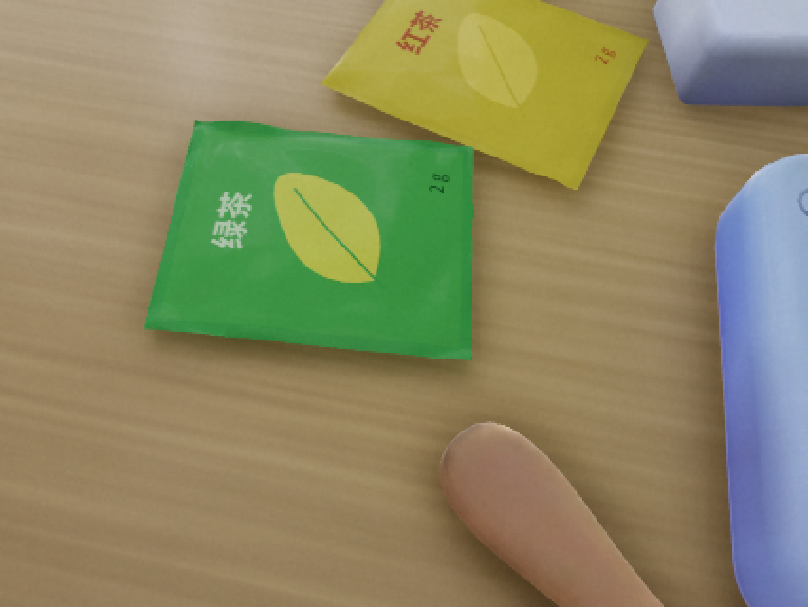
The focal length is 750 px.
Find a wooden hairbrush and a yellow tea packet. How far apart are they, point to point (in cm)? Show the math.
Wooden hairbrush: at (499, 463), depth ≈ 15.0 cm
Yellow tea packet: at (475, 80), depth ≈ 21.1 cm
Gap across the image ≈ 9.6 cm
Depth gap = 21.1 - 15.0 = 6.1 cm
Distance = √(gap across the image² + depth gap²) = √(9.6² + 6.1²) = 11.4 cm
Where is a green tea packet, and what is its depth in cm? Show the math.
Pixel: (401, 285)
Opposite edges: (171, 223), (472, 253)
Apparent size = √((472 - 171)² + (253 - 223)²) = 302 px
Actual size ≈ 7.5 cm
Distance = focal length · actual size / apparent size = 750 · 7.5 / 302 = 18.6 cm
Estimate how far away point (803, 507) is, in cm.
13.3
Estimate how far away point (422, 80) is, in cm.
21.1
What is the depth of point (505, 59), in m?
0.214
